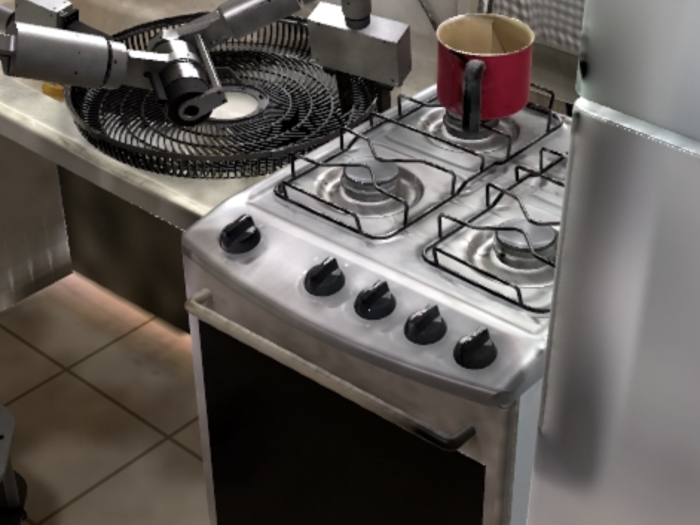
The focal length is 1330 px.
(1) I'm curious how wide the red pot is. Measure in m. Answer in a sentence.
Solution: The real width of the red pot is roughly 0.13 metres.
